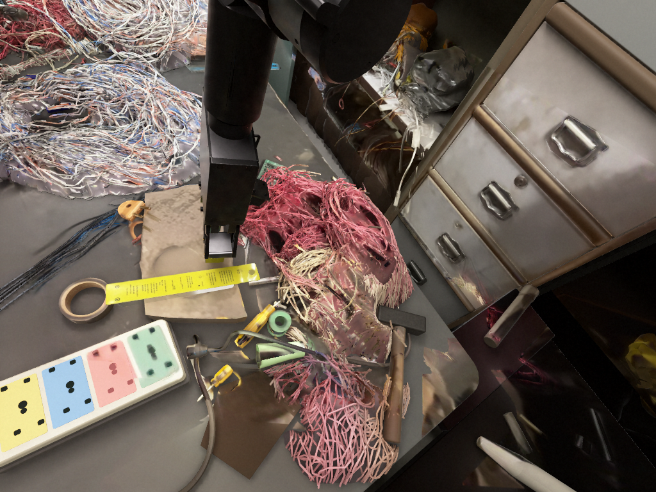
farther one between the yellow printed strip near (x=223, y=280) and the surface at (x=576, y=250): surface at (x=576, y=250)
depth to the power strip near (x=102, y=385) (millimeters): 396
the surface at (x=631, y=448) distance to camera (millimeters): 621
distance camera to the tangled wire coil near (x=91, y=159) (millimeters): 537
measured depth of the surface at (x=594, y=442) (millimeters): 608
